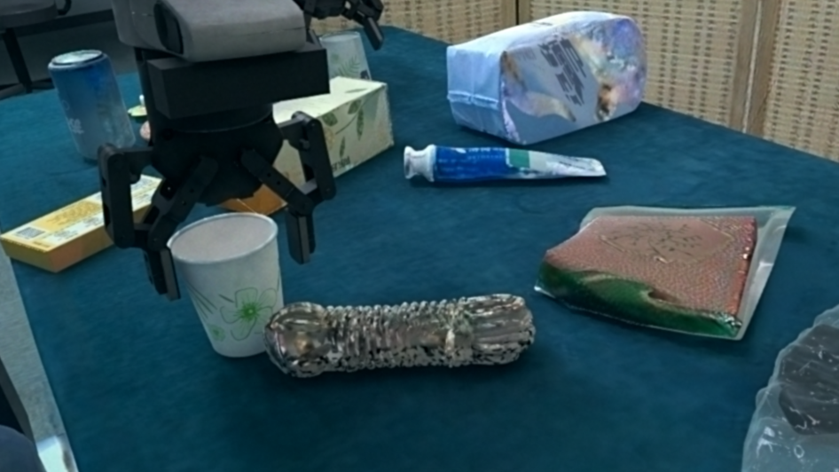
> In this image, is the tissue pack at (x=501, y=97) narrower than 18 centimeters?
yes
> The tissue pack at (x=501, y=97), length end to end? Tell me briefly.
The estimate for the length of the tissue pack at (x=501, y=97) is 23.7 centimeters.
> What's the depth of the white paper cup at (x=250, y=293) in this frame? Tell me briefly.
The estimated depth of the white paper cup at (x=250, y=293) from the camera is 51.5 centimeters.
